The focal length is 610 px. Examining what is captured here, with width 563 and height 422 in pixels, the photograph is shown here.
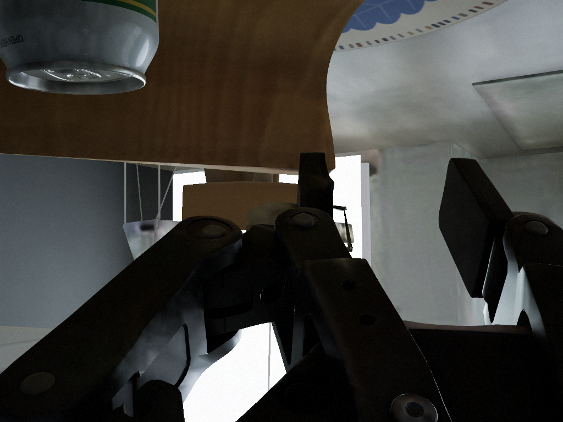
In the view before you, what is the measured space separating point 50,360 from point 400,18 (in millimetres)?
2026

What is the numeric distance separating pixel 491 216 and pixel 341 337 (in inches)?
2.55

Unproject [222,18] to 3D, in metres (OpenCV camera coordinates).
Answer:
(-0.044, -0.143, 0.450)

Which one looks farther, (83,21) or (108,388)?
(83,21)

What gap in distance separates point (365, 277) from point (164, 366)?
0.037 m

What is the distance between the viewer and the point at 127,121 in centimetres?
43.5

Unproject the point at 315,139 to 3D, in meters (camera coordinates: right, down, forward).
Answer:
(0.028, -0.058, 0.494)

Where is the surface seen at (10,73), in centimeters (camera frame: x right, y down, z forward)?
(-10.3, -5.2, 23.0)

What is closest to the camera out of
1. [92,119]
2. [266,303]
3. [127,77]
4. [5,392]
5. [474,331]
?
[5,392]

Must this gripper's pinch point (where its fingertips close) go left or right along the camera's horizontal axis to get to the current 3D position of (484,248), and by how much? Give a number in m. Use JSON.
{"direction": "right", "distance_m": 0.018}

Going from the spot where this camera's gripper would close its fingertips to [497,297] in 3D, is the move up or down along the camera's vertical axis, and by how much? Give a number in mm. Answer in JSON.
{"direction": "down", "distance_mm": 26}

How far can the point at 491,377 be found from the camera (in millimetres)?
90

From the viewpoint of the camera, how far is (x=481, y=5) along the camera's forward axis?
1872 millimetres

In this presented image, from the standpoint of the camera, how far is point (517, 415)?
84mm

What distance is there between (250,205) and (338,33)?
1111mm

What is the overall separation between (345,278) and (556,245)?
0.049m

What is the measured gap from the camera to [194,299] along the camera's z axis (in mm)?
110

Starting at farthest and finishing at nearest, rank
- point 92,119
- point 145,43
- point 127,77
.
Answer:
1. point 92,119
2. point 127,77
3. point 145,43

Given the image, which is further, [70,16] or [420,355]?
[70,16]

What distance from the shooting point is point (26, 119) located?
40.5 cm

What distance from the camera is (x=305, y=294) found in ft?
0.330

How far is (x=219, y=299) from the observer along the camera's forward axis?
12.0cm

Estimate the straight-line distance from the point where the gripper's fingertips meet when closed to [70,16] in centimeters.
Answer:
12.9

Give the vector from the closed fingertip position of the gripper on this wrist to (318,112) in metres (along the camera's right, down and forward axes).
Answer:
(0.003, -0.075, 0.329)

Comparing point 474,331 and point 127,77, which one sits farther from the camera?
point 127,77

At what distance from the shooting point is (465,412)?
84mm

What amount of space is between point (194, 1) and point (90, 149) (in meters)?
0.129
